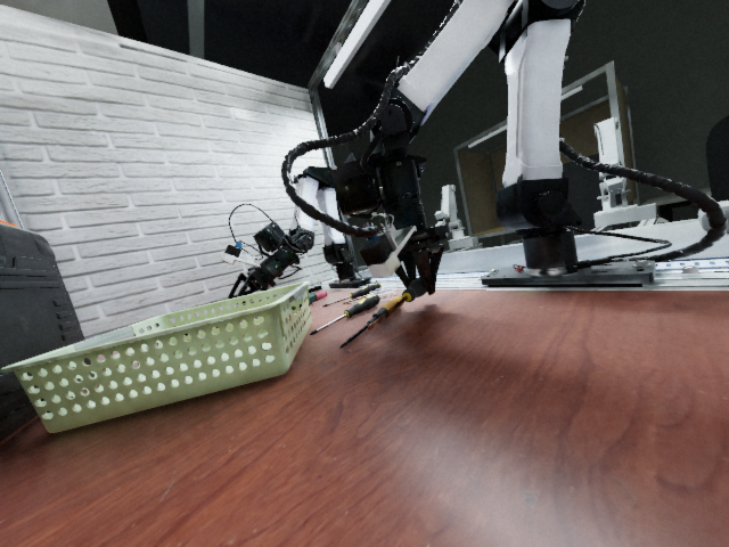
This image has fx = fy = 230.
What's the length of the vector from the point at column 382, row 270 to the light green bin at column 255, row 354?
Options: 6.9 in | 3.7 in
6.9 in

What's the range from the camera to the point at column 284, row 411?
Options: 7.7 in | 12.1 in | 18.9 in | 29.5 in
7.7 in

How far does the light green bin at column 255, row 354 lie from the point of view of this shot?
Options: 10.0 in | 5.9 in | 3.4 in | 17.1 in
10.0 in

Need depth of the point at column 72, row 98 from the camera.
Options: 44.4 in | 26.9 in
26.9 in

